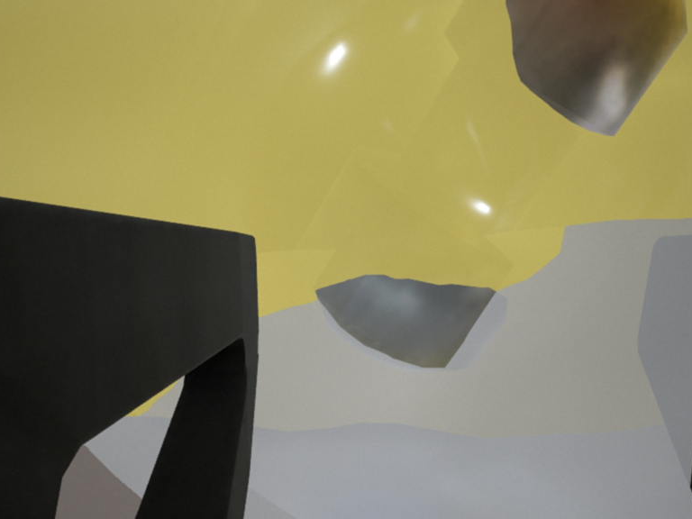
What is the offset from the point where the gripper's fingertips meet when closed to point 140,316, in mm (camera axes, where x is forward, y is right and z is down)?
(-52, -22, -1)

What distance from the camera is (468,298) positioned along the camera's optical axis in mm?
86

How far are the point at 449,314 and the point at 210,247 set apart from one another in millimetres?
37

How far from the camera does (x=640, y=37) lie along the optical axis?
7.8 centimetres

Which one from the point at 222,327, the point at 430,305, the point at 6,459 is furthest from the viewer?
the point at 430,305

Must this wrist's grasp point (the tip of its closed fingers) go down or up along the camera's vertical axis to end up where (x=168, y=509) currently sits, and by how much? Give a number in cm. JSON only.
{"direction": "down", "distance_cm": 1.7}

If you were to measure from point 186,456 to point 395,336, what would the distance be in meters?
0.027

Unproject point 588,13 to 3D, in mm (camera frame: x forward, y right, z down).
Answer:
(77, 23, -24)

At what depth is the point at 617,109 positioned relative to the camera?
0.083m

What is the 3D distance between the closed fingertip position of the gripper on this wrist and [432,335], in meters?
0.006

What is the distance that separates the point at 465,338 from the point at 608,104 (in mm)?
29

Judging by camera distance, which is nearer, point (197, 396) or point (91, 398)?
point (91, 398)

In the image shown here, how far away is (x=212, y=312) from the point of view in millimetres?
58

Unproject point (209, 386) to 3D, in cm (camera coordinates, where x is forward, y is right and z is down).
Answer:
(7.6, -1.3, 1.2)

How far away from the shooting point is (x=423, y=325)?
8.6cm

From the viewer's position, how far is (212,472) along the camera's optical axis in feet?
0.227

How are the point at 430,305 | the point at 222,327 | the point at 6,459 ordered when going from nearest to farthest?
the point at 6,459 < the point at 222,327 < the point at 430,305

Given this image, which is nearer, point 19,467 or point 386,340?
point 19,467

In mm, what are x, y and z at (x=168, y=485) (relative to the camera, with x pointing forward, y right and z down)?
(68, -16, 20)

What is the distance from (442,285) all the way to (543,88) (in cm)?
2.3

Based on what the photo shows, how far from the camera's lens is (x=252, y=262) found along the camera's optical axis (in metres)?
0.083

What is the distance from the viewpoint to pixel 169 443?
0.233 feet

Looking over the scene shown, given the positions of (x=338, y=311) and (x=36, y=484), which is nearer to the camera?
(x=36, y=484)

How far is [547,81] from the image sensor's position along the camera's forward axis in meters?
0.079

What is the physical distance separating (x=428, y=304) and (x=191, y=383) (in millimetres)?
27
